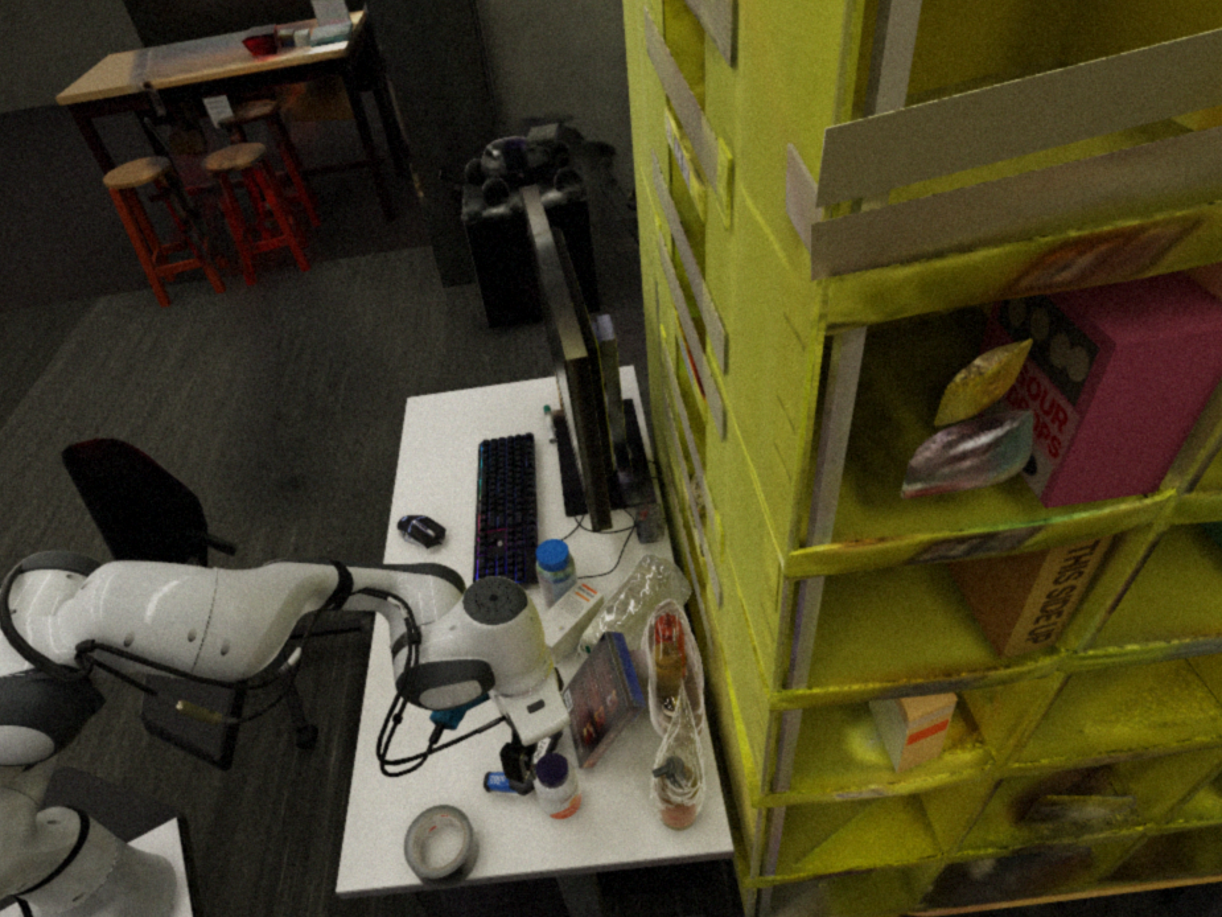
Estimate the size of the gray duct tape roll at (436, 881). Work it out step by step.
True size: about 11.3 cm
Edges: (423, 811), (459, 883)
Size in the image = sqrt((459 - 423)^2 + (883 - 811)^2) = 80 px
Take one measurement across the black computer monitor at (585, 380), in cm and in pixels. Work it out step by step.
True size: about 58.2 cm
Edges: (555, 227), (611, 510)
Size in the image = sqrt((611 - 555)^2 + (510 - 227)^2) = 288 px
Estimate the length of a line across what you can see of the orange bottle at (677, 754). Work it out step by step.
True size: about 18.1 cm
Edges: (677, 703), (677, 830)
Size in the image = 830 - 703 = 127 px
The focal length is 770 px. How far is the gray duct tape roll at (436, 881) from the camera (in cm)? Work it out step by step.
Depth = focal length * true size / size in the image = 770 * 11.3 / 80 = 108.8 cm
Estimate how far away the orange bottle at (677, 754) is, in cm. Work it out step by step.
Depth = focal length * true size / size in the image = 770 * 18.1 / 127 = 109.7 cm
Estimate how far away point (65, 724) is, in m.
0.69
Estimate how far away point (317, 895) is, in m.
1.85
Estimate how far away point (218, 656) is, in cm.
73.6
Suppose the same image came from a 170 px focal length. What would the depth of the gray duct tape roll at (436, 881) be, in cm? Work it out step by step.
Depth = focal length * true size / size in the image = 170 * 11.3 / 80 = 24.0 cm
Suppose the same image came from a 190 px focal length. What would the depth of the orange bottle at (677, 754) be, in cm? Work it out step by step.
Depth = focal length * true size / size in the image = 190 * 18.1 / 127 = 27.1 cm
